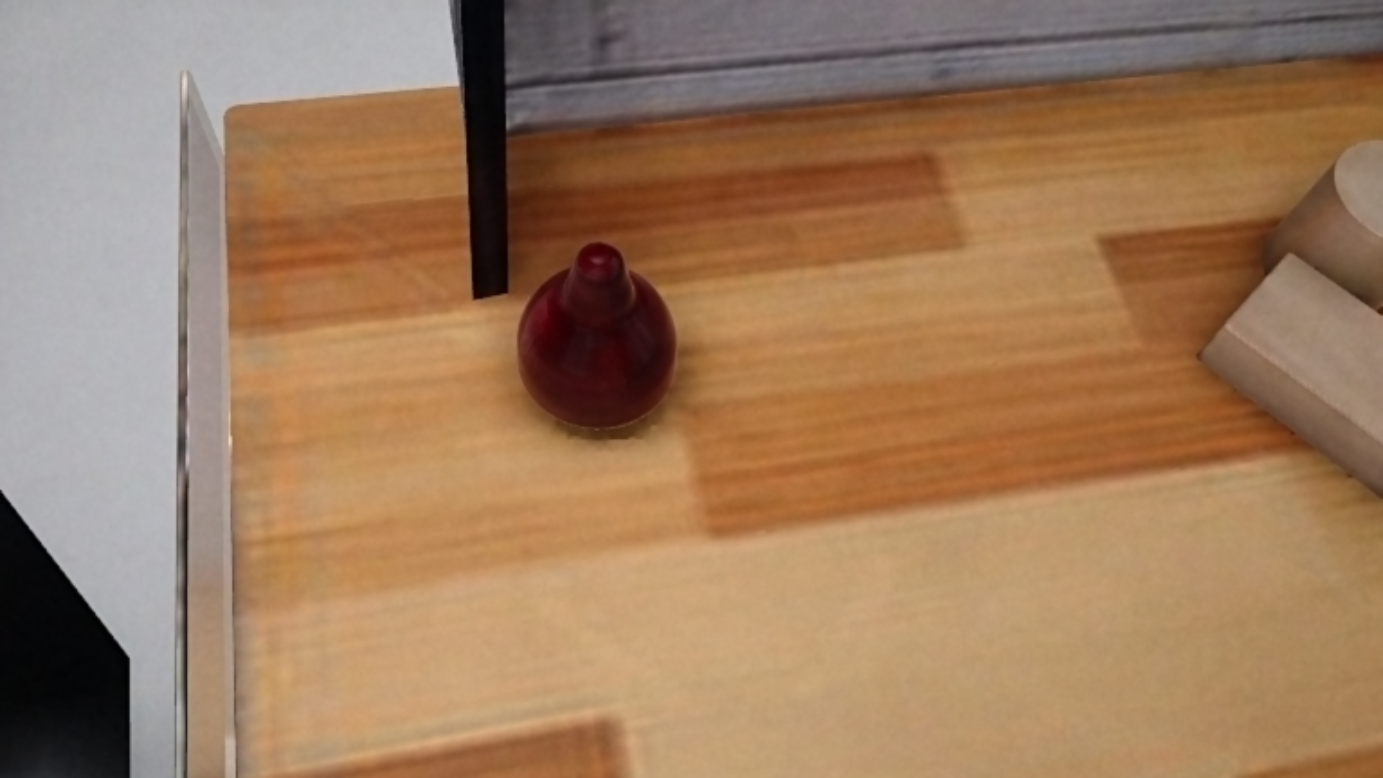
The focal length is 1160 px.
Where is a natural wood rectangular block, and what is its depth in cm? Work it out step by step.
Position in the image: (1337, 368)
Edge pixels: (1287, 428), (1376, 311)
Size in pixels = √((1376 - 1287)² + (428 - 311)²) = 147 px
Real size ≈ 3.1 cm
Distance = focal length × real size / size in pixels = 1160 × 3.1 / 147 = 24.5 cm
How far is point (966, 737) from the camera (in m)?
0.206
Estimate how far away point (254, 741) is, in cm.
19.5
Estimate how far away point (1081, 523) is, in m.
0.229
